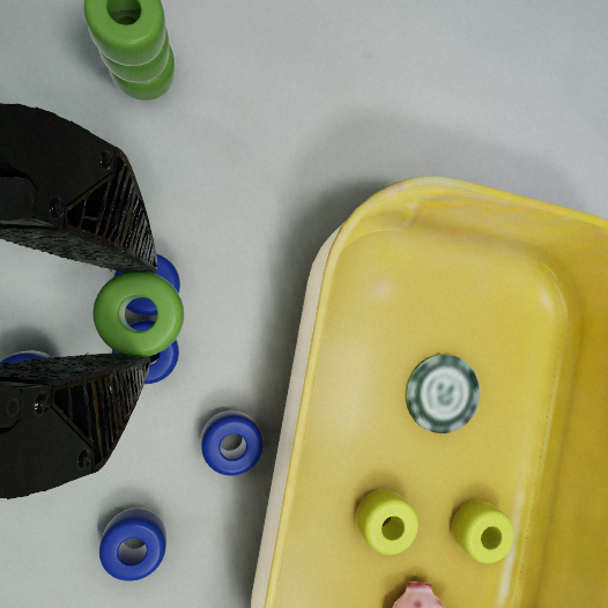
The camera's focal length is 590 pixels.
**Question:** what is distance of the blue bead @ (150, 528) to the camera
**Answer:** 25.6 cm

**Question:** Looking at the picture, what's the actual width of the blue bead @ (150, 528)?
**Answer:** 2.7 cm

**Question:** Find the true width of the green bead @ (119, 335).
**Answer:** 2.7 cm

**Question:** check: width of the yellow-green bead @ (371, 520) < 6 cm?
**Answer:** yes

**Question:** Looking at this photo, what's the depth of the yellow-green bead @ (371, 520)?
**Answer:** 27.9 cm

**Question:** The green white poker chip is how far from the camera?
**Answer:** 30.4 cm

